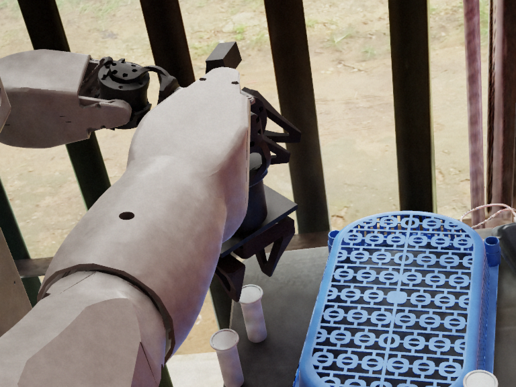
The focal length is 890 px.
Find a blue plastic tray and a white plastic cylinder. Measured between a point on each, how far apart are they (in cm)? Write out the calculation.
Blue plastic tray: at (480, 336), depth ≈ 91.7 cm
White plastic cylinder: at (249, 299), depth ≈ 98.1 cm
Difference across the image ≈ 23.9 cm
Depth difference = 98.1 − 91.7 = 6.4 cm
Distance = √(difference across the image² + depth difference²) = √(23.9² + 6.4²) = 24.7 cm
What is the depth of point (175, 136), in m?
0.710
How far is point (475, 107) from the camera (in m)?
1.132
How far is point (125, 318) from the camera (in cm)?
50.5
